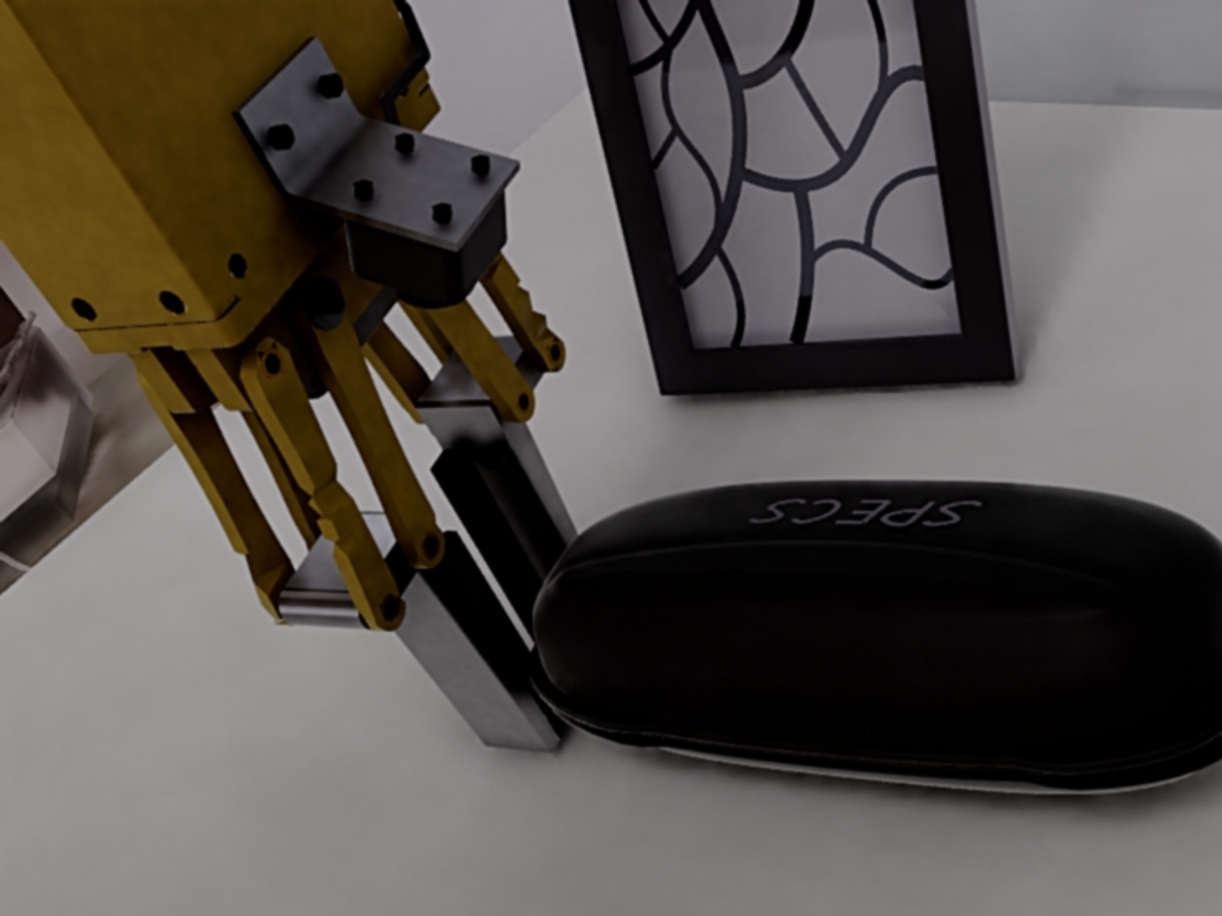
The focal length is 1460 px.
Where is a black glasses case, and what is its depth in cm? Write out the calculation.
Location: (665, 598)
Edges: (926, 785), (948, 480)
Apparent span = √((948 - 926)² + (785 - 480)²) = 306 px
Physical span ≈ 6.7 cm
Depth = focal length × physical span / apparent span = 1460 × 6.7 / 306 = 32.0 cm
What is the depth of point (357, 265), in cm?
27.8
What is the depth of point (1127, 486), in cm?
37.3
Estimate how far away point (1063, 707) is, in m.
0.274
